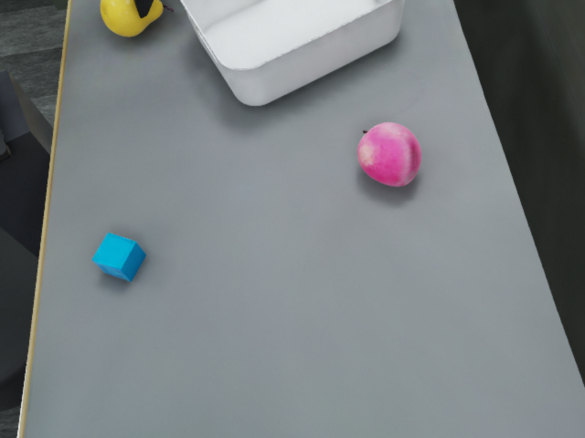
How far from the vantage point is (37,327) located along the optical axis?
725 mm

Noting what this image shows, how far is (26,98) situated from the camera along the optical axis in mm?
981

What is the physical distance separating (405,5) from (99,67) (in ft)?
1.541

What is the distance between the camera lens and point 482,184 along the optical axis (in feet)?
2.434

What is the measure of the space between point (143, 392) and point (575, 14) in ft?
2.568

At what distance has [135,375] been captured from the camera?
2.238ft

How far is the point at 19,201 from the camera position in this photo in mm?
976

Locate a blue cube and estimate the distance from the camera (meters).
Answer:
(121, 262), 0.708 meters

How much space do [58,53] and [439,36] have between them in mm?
1600

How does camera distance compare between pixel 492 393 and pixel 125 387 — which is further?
pixel 125 387

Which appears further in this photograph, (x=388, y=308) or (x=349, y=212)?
(x=349, y=212)

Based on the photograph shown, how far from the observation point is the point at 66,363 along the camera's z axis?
0.699 metres

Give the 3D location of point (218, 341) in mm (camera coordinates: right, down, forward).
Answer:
(-85, 140, 689)

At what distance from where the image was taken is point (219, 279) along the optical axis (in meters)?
0.725

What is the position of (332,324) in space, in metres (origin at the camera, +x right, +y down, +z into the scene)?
(0.045, 0.119, 0.682)

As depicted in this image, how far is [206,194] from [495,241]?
363 millimetres

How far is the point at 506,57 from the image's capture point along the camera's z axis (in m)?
1.200

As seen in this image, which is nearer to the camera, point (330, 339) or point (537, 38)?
point (330, 339)

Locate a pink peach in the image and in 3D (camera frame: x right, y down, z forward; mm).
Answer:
(399, 149), at (125, -81, 703)
